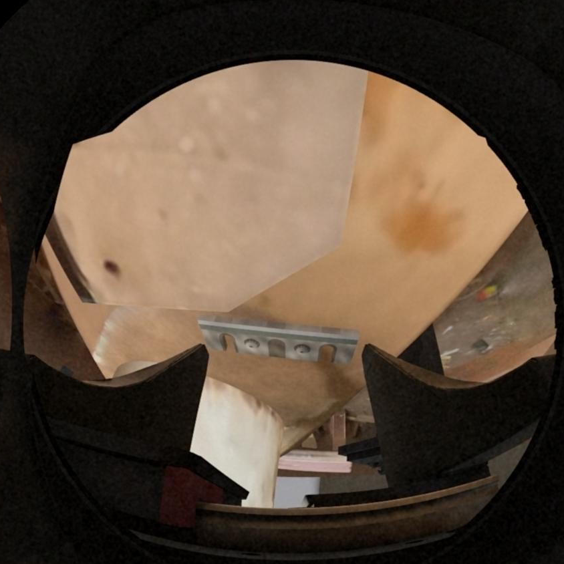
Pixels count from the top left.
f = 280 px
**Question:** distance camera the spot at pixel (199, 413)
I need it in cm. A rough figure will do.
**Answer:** 18

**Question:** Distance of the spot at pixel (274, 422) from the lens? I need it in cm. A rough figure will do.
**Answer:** 22

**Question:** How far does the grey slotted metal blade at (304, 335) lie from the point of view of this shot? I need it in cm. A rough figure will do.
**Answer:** 14

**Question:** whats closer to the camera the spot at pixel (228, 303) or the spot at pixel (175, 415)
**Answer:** spot at pixel (228, 303)

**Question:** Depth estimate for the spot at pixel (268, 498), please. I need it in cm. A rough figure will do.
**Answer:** 18

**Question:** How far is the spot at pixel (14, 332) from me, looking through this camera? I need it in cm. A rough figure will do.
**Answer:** 1

